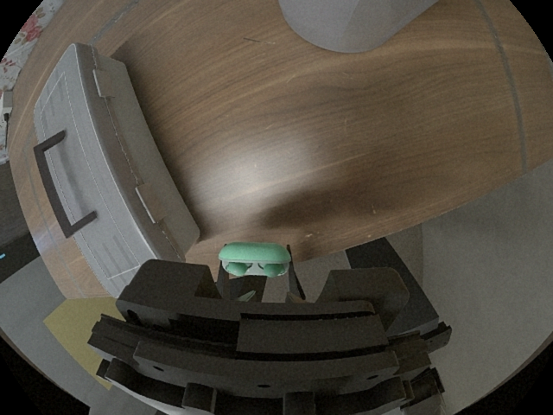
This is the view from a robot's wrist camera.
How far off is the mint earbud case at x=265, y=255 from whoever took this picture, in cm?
16 cm or so.
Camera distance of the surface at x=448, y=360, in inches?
It's about 33 in away.
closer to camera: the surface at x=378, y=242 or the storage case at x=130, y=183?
The storage case at x=130, y=183 is in front.
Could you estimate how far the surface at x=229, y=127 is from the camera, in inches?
9 in or so.
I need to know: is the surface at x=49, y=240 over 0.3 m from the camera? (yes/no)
yes
